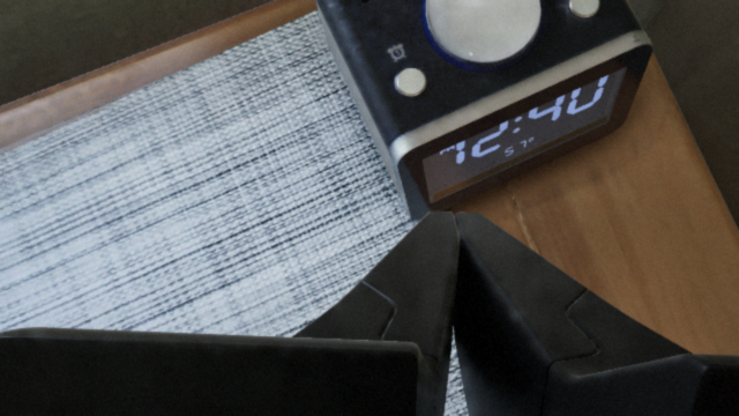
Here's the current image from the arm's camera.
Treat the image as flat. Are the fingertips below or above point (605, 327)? above
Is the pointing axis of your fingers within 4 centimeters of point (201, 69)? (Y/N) N
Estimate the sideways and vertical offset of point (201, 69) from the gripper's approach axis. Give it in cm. left by 10.0 centimeters, down by 1.8 centimeters
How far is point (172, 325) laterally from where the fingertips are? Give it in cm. left by 10.4 centimeters
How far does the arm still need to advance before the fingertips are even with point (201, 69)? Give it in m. 0.187 meters
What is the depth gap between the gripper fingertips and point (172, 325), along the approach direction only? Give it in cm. 12.4 centimeters
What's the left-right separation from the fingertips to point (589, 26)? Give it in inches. right by 2.1 inches
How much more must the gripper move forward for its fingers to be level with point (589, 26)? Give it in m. 0.132 meters
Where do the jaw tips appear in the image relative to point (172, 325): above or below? above
